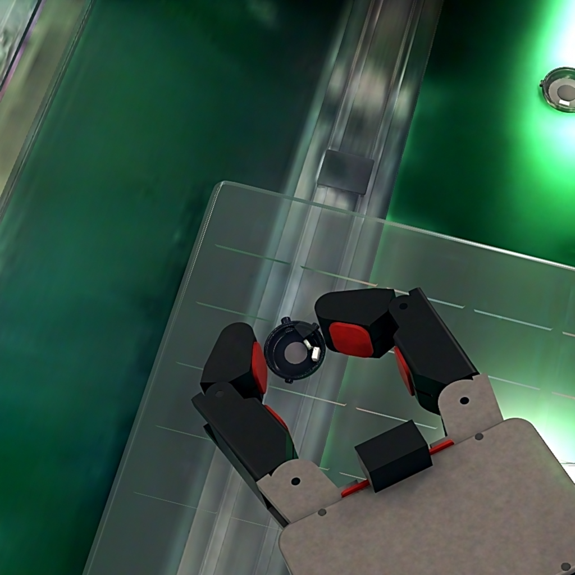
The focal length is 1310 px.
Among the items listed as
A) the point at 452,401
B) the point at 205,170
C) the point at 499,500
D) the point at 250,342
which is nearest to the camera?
the point at 499,500

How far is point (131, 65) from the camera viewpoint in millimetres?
1140

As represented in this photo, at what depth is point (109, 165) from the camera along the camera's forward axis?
1.090 m

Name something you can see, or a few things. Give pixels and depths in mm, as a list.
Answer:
- dark round housing (283, 341): 961 mm

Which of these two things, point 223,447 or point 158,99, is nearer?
point 223,447

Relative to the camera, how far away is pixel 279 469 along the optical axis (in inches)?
33.03

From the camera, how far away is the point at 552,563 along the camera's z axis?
0.750 meters

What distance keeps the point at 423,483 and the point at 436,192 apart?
0.346m

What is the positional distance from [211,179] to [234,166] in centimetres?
2.4

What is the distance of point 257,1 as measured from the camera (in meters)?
1.178

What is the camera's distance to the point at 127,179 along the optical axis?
3.558 ft

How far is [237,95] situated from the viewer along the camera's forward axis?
1128mm

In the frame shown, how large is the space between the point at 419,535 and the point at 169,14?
0.581m

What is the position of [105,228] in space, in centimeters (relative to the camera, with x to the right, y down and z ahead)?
(-14.8, -4.8, 106.2)

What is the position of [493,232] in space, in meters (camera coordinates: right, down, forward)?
(0.169, -0.045, 1.068)

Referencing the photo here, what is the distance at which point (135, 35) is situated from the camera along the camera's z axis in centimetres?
115.6

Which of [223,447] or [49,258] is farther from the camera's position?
[49,258]

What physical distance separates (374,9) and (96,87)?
259 mm
